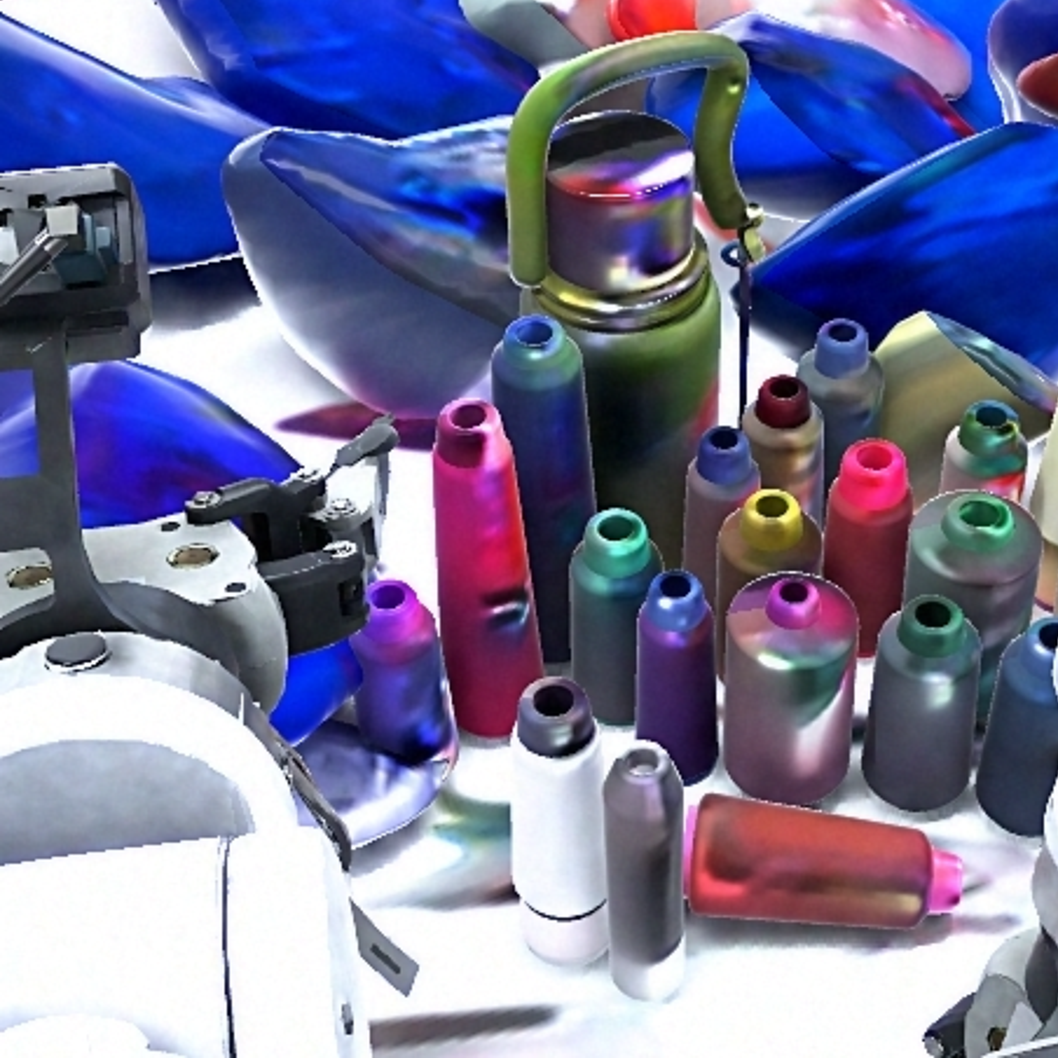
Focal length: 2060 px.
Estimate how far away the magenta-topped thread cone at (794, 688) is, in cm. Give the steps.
Real size ≈ 5.5 cm
Endpoints: (723, 686), (854, 691)
Size in pixels = √((854 - 723)² + (691 - 686)²) = 131 px
Depth = focal length × real size / size in pixels = 2060 × 5.5 / 131 = 86.5 cm
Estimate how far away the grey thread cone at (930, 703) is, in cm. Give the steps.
Real size ≈ 4.3 cm
Endpoints: (871, 698), (975, 708)
Size in pixels = √((975 - 871)² + (708 - 698)²) = 104 px
Depth = focal length × real size / size in pixels = 2060 × 4.3 / 104 = 85.2 cm
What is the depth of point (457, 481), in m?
0.835
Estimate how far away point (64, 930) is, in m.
0.347
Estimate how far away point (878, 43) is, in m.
1.168
